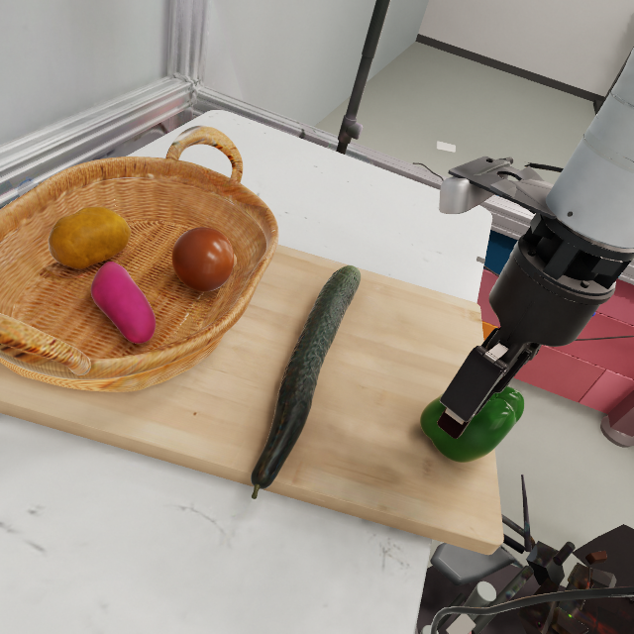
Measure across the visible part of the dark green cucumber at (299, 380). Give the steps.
Physical span ~ 3.4 cm
Edges: (283, 374), (315, 387)
Span in pixels = sqrt((315 - 283)**2 + (387 - 374)**2) = 35 px
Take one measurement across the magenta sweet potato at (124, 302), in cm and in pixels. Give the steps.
Physical span ~ 4.4 cm
Edges: (108, 317), (140, 289)
Span in pixels = sqrt((140 - 108)**2 + (317 - 289)**2) = 43 px
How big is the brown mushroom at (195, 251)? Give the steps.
Physical span ~ 7.0 cm
Edges: (180, 235), (225, 281)
Span in pixels = sqrt((225 - 180)**2 + (281 - 235)**2) = 64 px
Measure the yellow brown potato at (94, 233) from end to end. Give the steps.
Physical span ~ 8.5 cm
Edges: (50, 253), (124, 220)
Span in pixels = sqrt((124 - 50)**2 + (253 - 220)**2) = 81 px
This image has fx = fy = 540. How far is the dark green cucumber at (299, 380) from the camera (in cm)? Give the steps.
Distance = focal length * physical span / span in pixels = 540 * 3.4 / 35 = 52.5 cm
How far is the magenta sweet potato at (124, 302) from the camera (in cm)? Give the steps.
Distance = focal length * physical span / span in pixels = 540 * 4.4 / 43 = 55.3 cm
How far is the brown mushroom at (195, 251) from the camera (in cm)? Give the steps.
Distance = focal length * physical span / span in pixels = 540 * 7.0 / 64 = 59.1 cm
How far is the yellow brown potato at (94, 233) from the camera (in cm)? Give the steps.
Distance = focal length * physical span / span in pixels = 540 * 8.5 / 81 = 56.7 cm
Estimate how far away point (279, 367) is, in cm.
56.5
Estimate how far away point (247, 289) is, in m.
0.529
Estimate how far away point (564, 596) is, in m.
0.285
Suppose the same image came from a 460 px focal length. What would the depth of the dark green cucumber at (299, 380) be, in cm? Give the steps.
Distance = focal length * physical span / span in pixels = 460 * 3.4 / 35 = 44.7 cm
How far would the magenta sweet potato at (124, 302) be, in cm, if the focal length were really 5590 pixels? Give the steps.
Distance = focal length * physical span / span in pixels = 5590 * 4.4 / 43 = 572.0 cm
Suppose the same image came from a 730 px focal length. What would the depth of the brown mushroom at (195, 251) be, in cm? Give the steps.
Distance = focal length * physical span / span in pixels = 730 * 7.0 / 64 = 79.8 cm
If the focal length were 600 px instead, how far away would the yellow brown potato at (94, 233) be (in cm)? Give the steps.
Distance = focal length * physical span / span in pixels = 600 * 8.5 / 81 = 63.0 cm
